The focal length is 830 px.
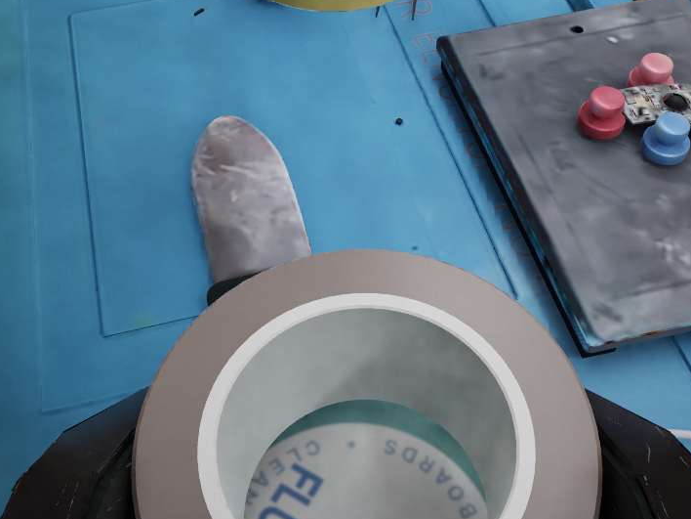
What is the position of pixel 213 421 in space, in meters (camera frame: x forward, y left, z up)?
(0.088, 0.014, -0.017)

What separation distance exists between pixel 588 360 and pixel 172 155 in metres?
0.145

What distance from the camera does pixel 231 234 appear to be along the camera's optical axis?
0.249 meters

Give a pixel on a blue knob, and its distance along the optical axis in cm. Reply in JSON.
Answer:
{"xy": [663, 140], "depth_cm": 24.1}

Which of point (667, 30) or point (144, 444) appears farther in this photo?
point (667, 30)

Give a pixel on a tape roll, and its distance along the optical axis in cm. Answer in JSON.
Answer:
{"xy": [519, 439], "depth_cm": 8.6}

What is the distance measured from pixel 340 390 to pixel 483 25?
8.90 inches

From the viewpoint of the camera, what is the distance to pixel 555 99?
265 mm

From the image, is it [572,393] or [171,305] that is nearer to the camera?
[572,393]

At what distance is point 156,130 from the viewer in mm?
278

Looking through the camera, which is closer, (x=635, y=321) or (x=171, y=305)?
(x=635, y=321)

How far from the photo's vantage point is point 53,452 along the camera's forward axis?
3.35 inches

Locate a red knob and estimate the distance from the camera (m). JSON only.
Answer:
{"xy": [648, 71], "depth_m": 0.255}

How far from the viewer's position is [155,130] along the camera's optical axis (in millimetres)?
278

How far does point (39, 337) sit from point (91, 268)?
2.6 centimetres

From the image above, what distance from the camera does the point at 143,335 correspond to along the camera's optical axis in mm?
232

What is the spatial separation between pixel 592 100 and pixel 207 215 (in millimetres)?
122

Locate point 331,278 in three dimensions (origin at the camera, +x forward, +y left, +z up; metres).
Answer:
(0.098, 0.002, -0.002)

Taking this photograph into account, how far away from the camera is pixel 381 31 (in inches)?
12.06

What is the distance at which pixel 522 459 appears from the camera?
0.278ft
